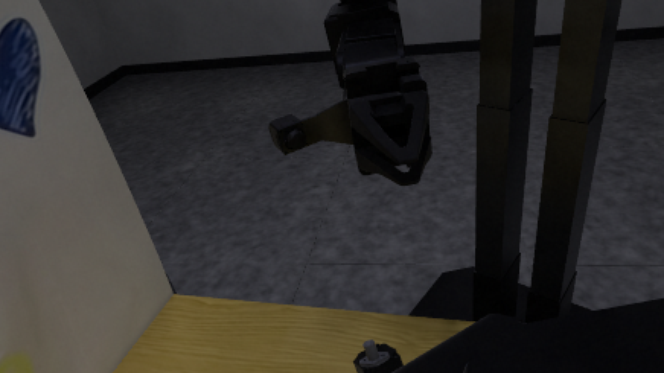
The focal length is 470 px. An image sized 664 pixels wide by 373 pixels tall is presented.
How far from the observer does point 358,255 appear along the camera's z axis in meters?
1.747

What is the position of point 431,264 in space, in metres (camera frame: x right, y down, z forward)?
(0.360, 0.280, 1.634)

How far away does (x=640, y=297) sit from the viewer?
1340 millimetres

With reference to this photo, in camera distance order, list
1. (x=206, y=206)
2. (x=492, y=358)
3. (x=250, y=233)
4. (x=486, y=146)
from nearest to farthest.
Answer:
(x=492, y=358) → (x=486, y=146) → (x=250, y=233) → (x=206, y=206)

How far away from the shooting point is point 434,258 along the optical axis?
165.7 cm

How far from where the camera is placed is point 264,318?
56.9 cm

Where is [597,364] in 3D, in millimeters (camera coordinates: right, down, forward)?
(66, 44, 108)

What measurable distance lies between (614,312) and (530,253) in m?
1.599

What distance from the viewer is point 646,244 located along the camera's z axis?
1.517 m

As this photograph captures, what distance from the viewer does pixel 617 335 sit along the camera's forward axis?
116 millimetres

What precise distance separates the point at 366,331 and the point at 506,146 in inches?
11.66

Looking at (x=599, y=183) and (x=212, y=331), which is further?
(x=599, y=183)

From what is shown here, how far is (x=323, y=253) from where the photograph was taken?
179.1cm

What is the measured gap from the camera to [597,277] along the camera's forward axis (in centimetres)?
143.7

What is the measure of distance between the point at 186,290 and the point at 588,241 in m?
1.472

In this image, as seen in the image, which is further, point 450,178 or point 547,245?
point 450,178

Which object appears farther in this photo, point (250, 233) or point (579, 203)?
point (250, 233)

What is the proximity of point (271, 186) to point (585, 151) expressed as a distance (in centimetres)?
183.6

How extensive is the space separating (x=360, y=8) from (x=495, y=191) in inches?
12.46

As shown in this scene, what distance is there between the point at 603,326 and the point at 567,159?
1.558 feet

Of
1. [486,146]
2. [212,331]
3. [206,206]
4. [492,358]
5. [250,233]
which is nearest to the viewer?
[492,358]

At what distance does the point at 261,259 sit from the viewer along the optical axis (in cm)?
182.8

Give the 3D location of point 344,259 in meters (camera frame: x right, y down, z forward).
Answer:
(0.052, 0.275, 1.740)
